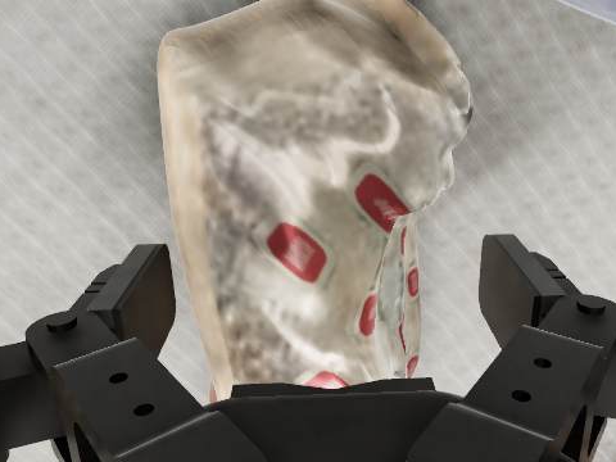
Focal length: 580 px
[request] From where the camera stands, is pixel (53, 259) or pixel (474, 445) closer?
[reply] pixel (474, 445)
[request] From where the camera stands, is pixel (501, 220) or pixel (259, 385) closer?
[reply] pixel (259, 385)
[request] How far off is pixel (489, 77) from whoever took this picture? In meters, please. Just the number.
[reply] 0.184
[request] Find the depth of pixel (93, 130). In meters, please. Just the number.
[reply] 0.191
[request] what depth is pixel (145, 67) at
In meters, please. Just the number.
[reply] 0.184
